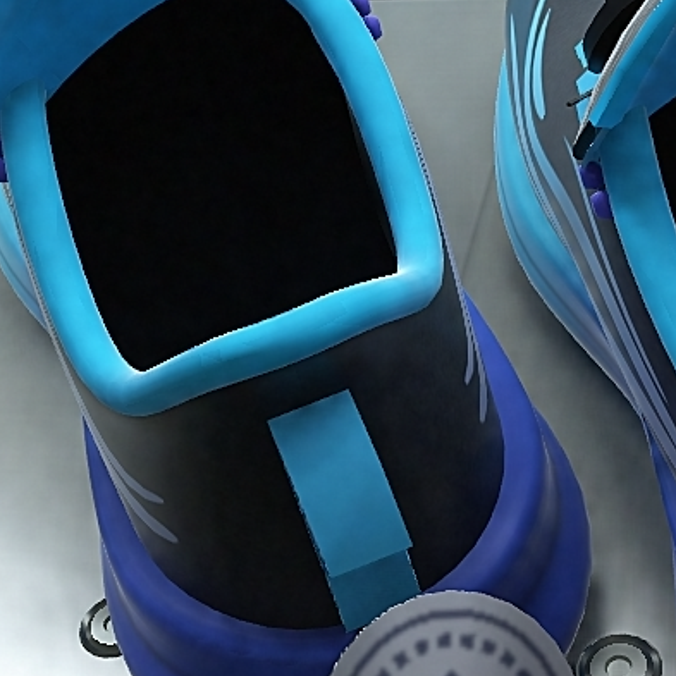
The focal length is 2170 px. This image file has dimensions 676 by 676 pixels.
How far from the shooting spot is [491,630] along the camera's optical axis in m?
0.379

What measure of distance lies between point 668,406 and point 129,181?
7.14 inches

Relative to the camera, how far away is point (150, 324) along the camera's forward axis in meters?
0.472

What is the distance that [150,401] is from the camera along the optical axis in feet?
1.165

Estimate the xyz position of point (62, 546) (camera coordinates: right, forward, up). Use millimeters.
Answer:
(-59, 467, -45)

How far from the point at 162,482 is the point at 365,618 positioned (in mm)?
43

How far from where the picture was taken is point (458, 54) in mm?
553

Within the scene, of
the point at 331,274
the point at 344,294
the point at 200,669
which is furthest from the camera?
the point at 331,274

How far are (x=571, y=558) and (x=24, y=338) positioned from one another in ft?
0.540

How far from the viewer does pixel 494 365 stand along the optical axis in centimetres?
42.6

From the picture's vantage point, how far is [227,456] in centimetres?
36.2

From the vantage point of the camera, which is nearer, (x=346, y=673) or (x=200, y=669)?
(x=346, y=673)

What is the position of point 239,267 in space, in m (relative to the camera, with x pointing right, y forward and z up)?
(-0.022, 0.478, 0.016)

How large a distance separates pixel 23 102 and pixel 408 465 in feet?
0.349

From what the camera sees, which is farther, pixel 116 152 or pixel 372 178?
pixel 116 152

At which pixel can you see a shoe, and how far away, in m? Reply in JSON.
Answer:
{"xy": [238, 212], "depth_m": 0.490}

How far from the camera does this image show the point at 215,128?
513 mm

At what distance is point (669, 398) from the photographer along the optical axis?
36.4 centimetres
